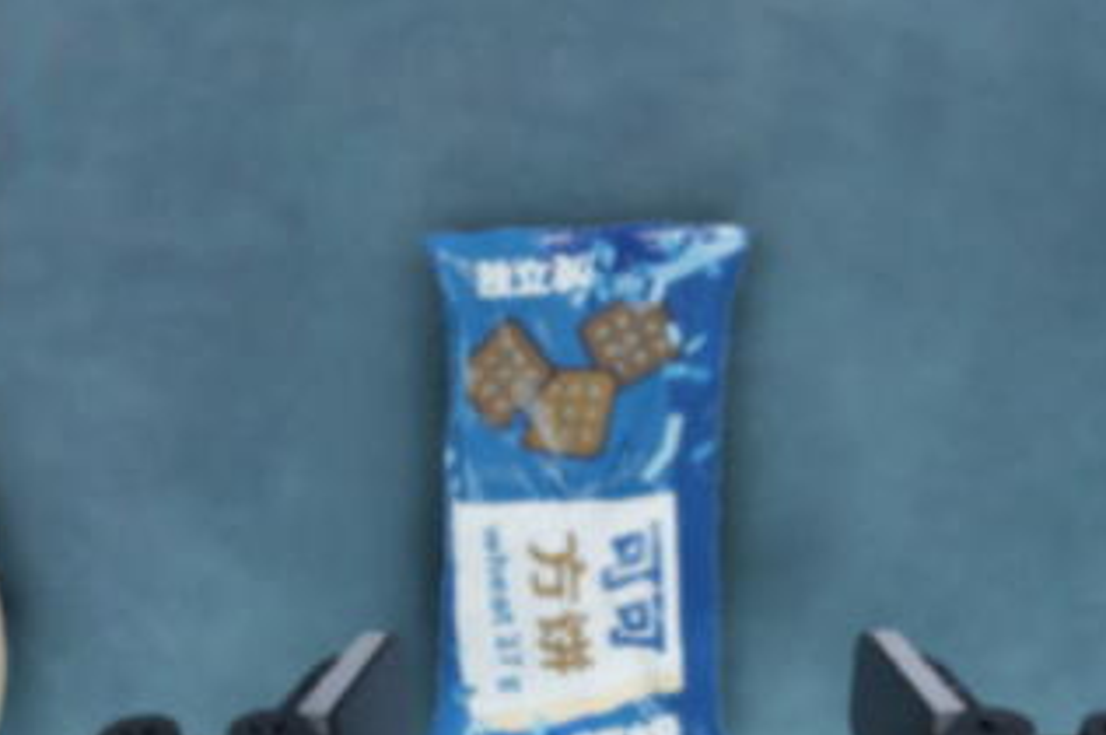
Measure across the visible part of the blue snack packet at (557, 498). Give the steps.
True span: about 5.3 cm
Edges: (444, 499), (716, 497)
Span in the image = sqrt((716 - 444)^2 + (499 - 497)^2) = 272 px
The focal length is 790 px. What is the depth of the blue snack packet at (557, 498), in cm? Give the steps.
Distance from the camera = focal length * true span / span in the image = 790 * 5.3 / 272 = 15.4 cm
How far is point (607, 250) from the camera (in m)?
0.146
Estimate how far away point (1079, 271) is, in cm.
16.0
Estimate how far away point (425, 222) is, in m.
0.159
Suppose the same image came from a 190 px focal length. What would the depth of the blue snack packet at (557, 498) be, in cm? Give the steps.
Distance from the camera = focal length * true span / span in the image = 190 * 5.3 / 272 = 3.7 cm
